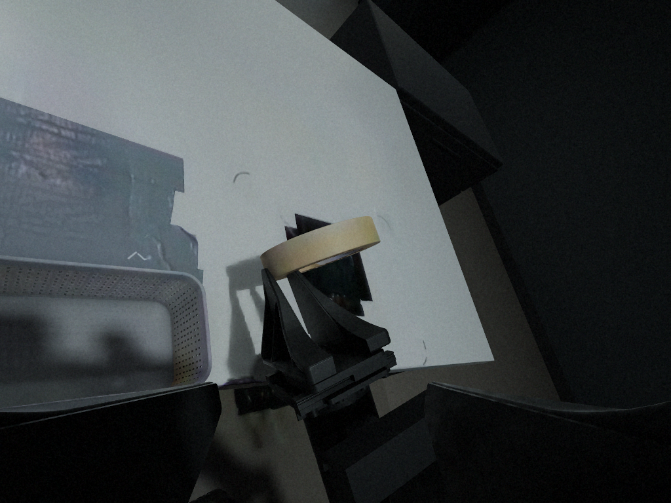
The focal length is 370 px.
the beige tape at (350, 231) vs the spot at (248, 289) nearer = the beige tape at (350, 231)
range to the spot at (455, 193) = 1908mm
the spot at (420, 422) vs the spot at (402, 129) nearer = the spot at (420, 422)
Distance (the spot at (35, 97), the beige tape at (350, 231)) = 324mm
3D dist the spot at (420, 422) to the spot at (455, 193) = 1835mm
the spot at (411, 460) to the spot at (248, 289) dist = 265mm
the spot at (411, 460) camera range = 203mm
the spot at (90, 26)/the spot at (35, 97) farther from lens = the spot at (90, 26)
